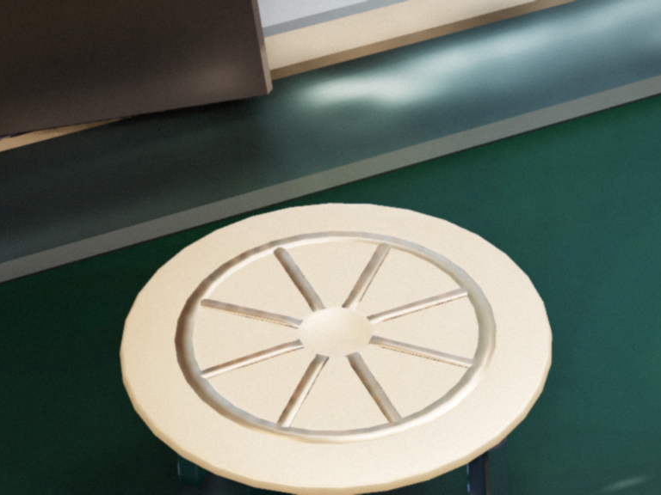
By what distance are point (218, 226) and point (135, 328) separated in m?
0.13

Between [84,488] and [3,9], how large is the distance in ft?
0.50

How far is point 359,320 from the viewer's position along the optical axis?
813mm

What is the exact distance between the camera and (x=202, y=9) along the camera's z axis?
37.08 inches

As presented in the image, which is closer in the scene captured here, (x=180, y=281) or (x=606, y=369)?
(x=180, y=281)

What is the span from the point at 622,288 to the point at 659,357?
31mm

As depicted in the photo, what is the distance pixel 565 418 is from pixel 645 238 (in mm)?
80

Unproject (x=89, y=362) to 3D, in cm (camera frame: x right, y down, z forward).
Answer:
(-6.7, 3.2, 89.5)

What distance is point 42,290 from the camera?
919 millimetres

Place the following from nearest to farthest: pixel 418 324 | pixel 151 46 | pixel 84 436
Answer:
1. pixel 418 324
2. pixel 84 436
3. pixel 151 46

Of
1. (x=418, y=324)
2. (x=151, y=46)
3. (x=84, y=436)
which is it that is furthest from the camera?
(x=151, y=46)

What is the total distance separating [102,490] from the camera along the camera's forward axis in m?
0.86

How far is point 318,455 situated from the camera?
0.78 m

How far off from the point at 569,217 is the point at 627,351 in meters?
0.06

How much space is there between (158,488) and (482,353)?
0.348 ft

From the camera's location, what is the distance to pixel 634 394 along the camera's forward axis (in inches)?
34.54

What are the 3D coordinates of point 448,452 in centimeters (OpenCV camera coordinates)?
(2.8, 4.9, 77.7)

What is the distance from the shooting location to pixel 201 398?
793 mm

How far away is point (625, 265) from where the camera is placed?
91.9 centimetres

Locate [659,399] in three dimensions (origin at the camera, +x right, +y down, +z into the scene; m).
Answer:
(0.089, 0.041, 0.876)

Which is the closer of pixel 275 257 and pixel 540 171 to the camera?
pixel 275 257

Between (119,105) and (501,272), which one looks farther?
(119,105)

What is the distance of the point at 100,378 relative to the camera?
890 mm
